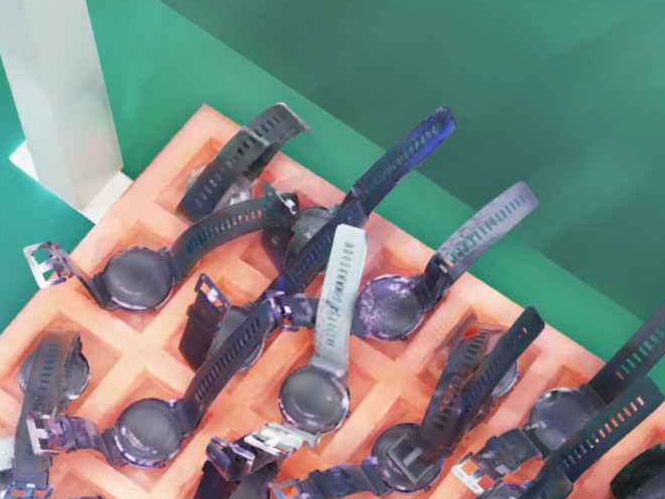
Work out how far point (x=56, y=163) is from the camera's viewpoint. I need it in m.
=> Roughly 1.54 meters
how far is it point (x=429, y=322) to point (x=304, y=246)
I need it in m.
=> Roughly 0.09 meters
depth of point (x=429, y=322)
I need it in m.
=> Roughly 1.51 meters
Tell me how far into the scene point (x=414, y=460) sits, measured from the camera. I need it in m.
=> Roughly 1.46 meters
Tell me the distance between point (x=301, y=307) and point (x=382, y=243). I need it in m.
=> Roughly 0.09 meters
